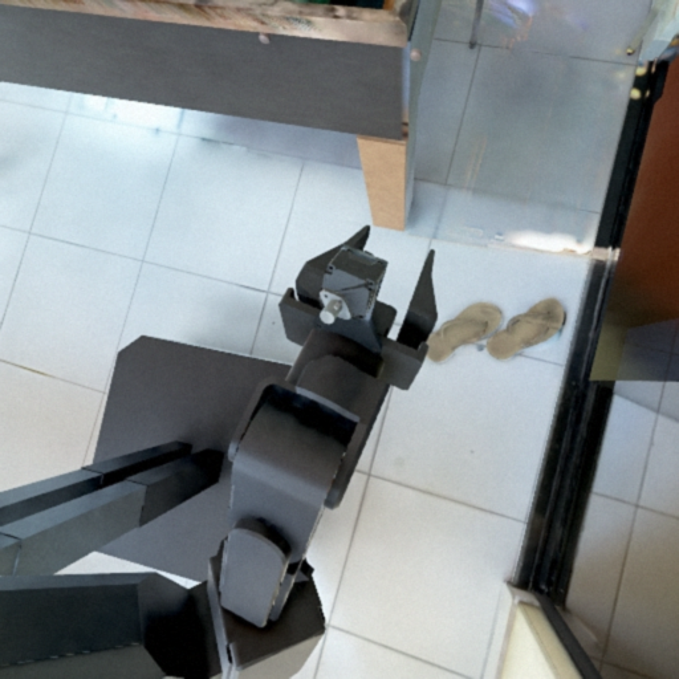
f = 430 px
Query: depth of the beige flip flop @ (451, 338)
A. 1319 mm
B. 799 mm
Result: A
Query: How far away does point (360, 261) sit from the point where this was shot?
A. 2012 mm
B. 448 mm
C. 949 mm
D. 211 mm
Result: D
Query: From the camera, how far is point (218, 512)?
A. 2234 mm
B. 1132 mm
C. 1590 mm
D. 805 mm
Result: B
Query: Taking point (365, 375) as the closer one, how much farther is point (649, 92)?
A. 1032 mm
B. 1888 mm
Result: A
Query: Please tell me the depth of point (653, 94) as seen from the camera.
A. 748 mm
B. 1282 mm
C. 2197 mm
Result: B
Query: Using depth, how far is point (584, 586) from the beige flip flop @ (451, 338)?
A. 496 mm
B. 791 mm
Result: B
Query: So how far away from us is point (584, 586) in this picture?
A. 1211 mm
B. 1776 mm
C. 2604 mm
Result: A
